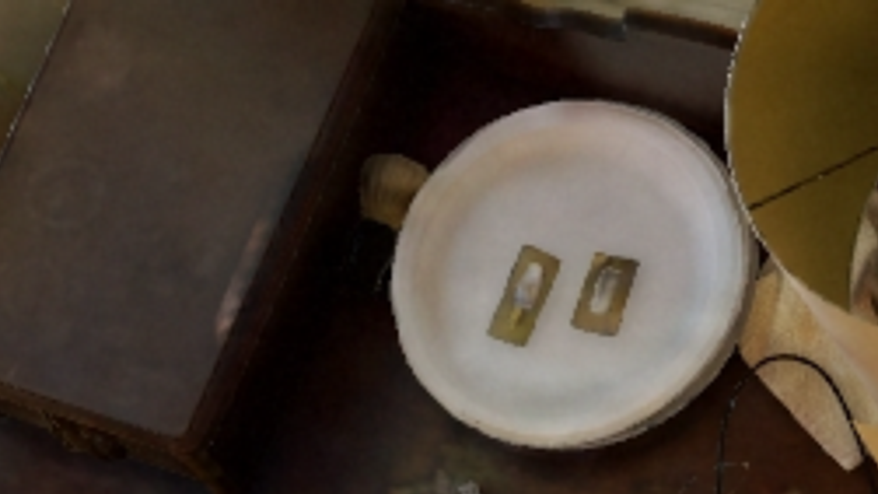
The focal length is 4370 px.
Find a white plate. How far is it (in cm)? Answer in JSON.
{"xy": [652, 204], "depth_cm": 309.2}
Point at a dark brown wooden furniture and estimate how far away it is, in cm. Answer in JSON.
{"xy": [211, 264], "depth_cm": 307.3}
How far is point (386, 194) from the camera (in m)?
3.135
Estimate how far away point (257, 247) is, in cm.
306.6
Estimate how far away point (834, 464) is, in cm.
301.4
